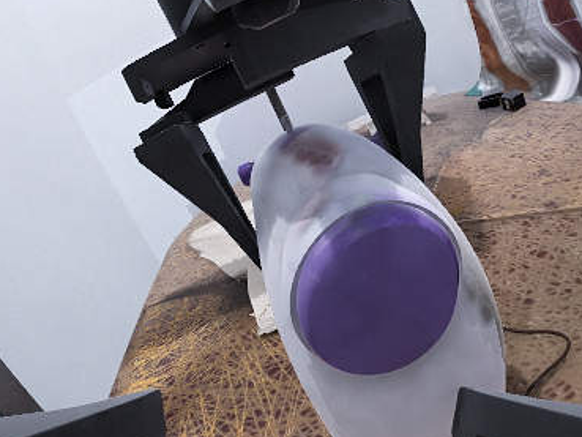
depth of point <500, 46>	90cm.
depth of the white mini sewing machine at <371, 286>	13cm.
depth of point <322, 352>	13cm.
